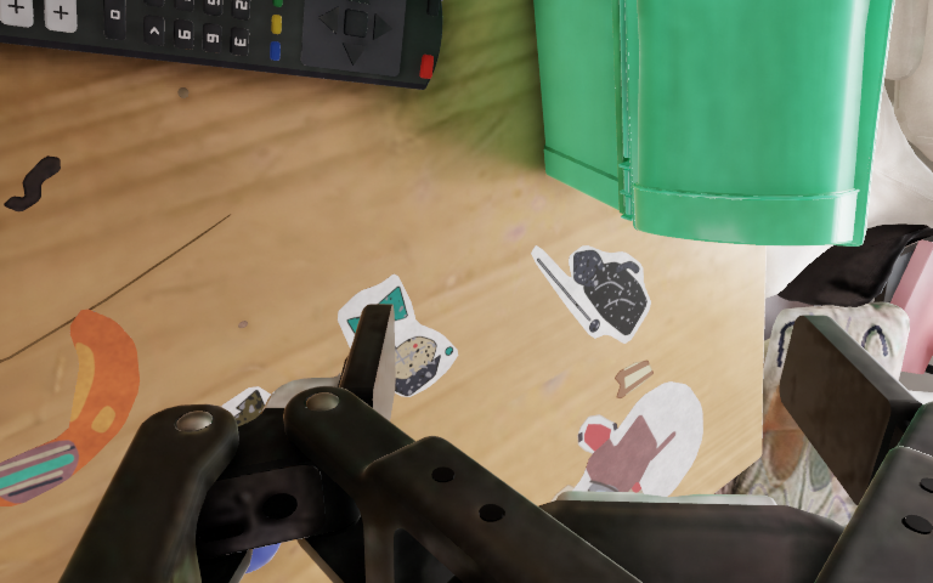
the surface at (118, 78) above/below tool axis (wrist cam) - 1.7 inches up
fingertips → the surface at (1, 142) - 6.7 inches
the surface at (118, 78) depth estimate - 8.4 inches
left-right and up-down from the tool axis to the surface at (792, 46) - 2.2 inches right / 2.2 inches up
